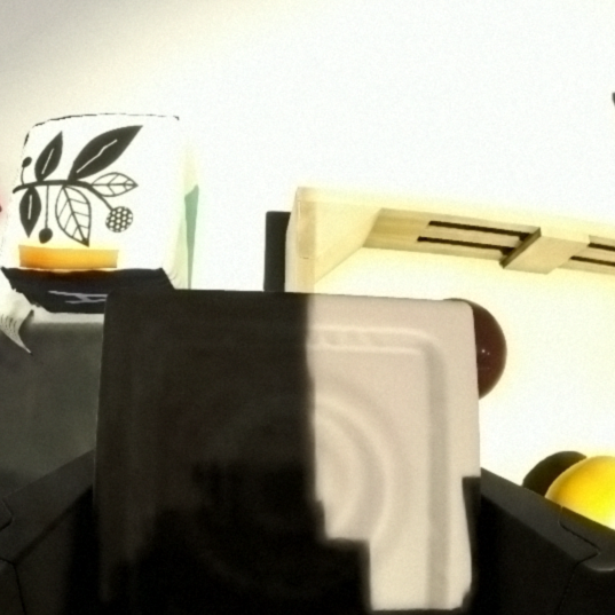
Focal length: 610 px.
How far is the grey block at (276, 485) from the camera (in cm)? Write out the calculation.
True size: about 5.2 cm
Endpoints: (94, 480), (480, 491)
Size in the image = sqrt((480 - 94)^2 + (491 - 480)^2) = 386 px
Distance from the camera = focal length * true size / size in the image = 610 * 5.2 / 386 = 8.2 cm
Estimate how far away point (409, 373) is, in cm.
8.2
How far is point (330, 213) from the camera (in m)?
0.268
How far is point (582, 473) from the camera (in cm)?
25.7
